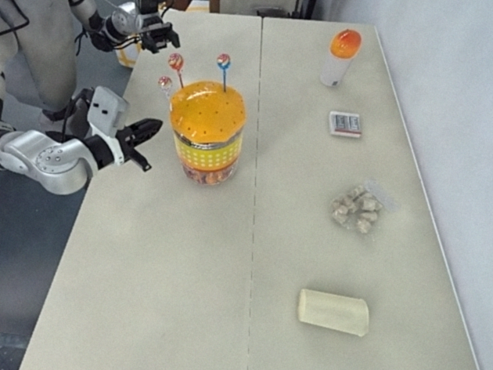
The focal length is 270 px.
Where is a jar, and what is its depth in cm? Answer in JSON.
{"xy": [199, 157], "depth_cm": 54.7}
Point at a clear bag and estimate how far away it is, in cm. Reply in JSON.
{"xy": [356, 212], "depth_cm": 59.5}
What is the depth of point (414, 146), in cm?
74.6
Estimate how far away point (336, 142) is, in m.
0.737
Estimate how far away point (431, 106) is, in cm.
69.4
